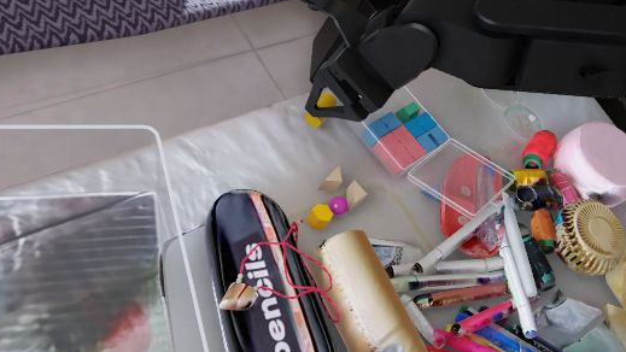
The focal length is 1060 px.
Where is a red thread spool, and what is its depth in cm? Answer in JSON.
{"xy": [538, 151], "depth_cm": 120.5}
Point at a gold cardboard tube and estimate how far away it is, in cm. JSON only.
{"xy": [387, 324], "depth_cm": 95.8}
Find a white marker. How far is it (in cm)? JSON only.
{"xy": [477, 227], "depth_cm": 111.0}
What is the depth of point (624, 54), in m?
0.94
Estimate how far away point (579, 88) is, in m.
0.98
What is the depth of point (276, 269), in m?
0.96
